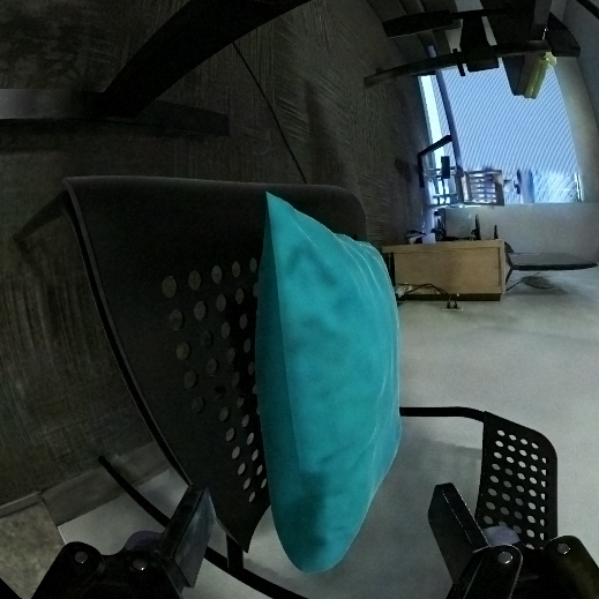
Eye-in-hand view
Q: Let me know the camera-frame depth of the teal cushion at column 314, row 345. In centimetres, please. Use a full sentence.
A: From the lens, the teal cushion at column 314, row 345 is about 16.3 cm away.
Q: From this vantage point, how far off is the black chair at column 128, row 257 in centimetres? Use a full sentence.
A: The black chair at column 128, row 257 lies at roughly 15.1 cm from the camera.
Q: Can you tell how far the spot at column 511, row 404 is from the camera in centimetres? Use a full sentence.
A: The distance from the camera to the spot at column 511, row 404 is 57.5 cm.
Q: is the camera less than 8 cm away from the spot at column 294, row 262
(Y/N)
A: N
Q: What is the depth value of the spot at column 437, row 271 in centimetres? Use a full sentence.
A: The camera is separated from the spot at column 437, row 271 by 161.9 cm.
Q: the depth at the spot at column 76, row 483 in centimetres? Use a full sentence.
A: From the lens, the spot at column 76, row 483 is about 41.9 cm away.
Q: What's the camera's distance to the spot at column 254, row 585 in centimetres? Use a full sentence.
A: From the viewpoint of this photo, the spot at column 254, row 585 is 20.5 cm away.
